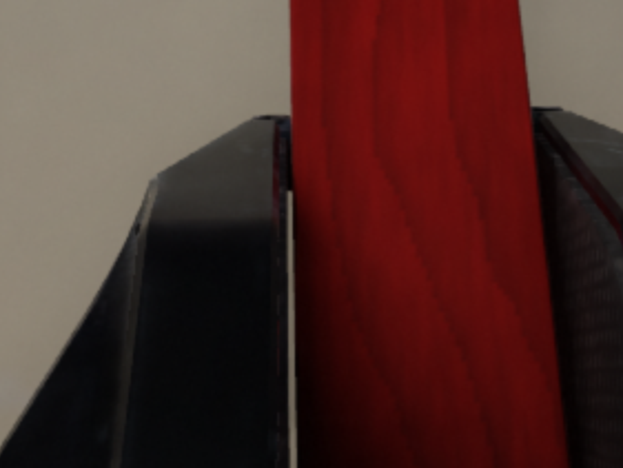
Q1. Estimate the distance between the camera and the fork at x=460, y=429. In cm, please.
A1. 8.4 cm

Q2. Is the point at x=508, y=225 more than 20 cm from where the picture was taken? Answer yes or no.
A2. no

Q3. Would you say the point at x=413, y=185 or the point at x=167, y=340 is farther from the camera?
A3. the point at x=413, y=185

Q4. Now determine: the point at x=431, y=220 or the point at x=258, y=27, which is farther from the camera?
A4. the point at x=258, y=27

